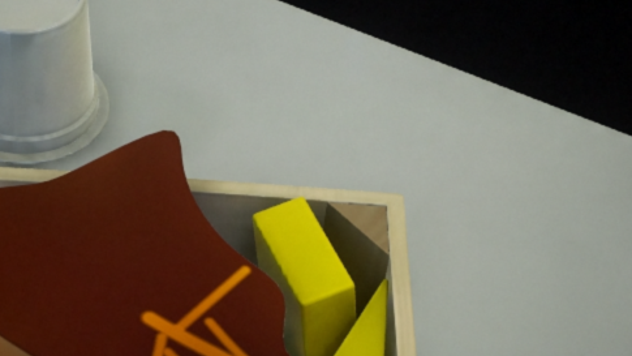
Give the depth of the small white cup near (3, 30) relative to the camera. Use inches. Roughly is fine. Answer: approx. 16 in
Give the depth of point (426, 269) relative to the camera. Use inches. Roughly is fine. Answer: approx. 17 in
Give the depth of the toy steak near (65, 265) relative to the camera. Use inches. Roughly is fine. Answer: approx. 12 in
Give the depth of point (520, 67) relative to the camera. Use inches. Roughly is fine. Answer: approx. 64 in
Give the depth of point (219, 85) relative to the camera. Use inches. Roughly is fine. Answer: approx. 18 in
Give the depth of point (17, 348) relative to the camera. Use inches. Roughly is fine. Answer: approx. 12 in
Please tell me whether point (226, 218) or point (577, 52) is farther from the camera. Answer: point (577, 52)
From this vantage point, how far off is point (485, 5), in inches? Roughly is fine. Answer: approx. 67 in
